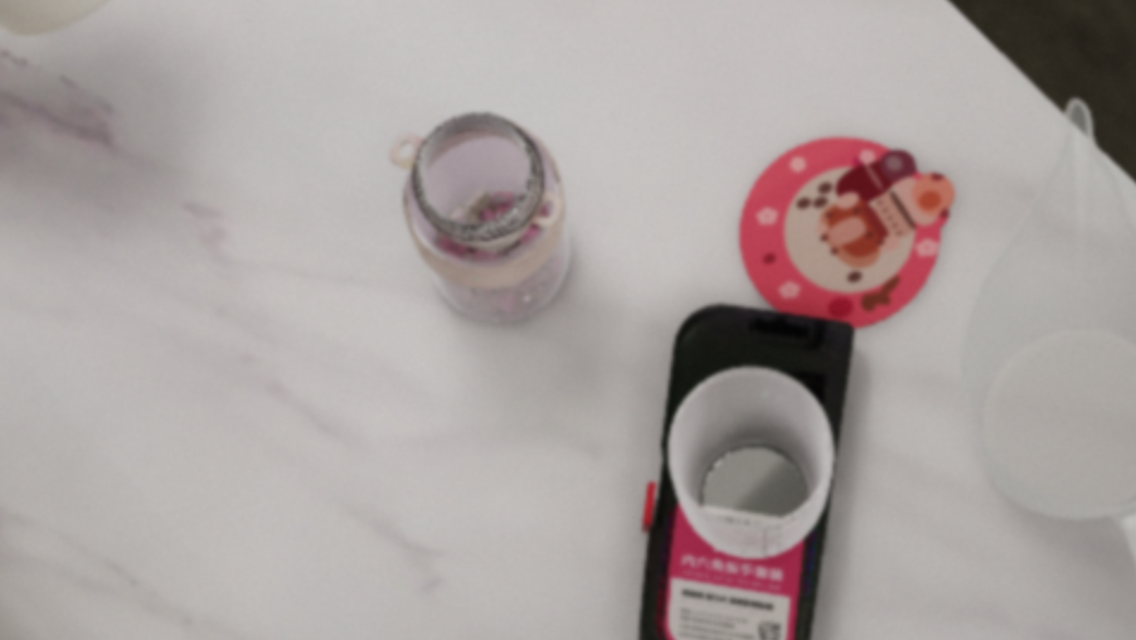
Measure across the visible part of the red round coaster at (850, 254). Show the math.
Actual size ≈ 11.3 cm
Opposite edges: (744, 203), (935, 258)
Size in the image = √((935 − 744)² + (258 − 203)²) = 199 px
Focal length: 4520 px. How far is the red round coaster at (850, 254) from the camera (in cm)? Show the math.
Depth = focal length × actual size / size in the image = 4520 × 11.3 / 199 = 256.7 cm
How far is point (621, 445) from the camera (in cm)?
256.4
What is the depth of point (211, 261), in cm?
259.5
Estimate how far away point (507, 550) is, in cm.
255.1
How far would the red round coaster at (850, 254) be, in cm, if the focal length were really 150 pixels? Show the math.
Depth = focal length × actual size / size in the image = 150 × 11.3 / 199 = 8.5 cm
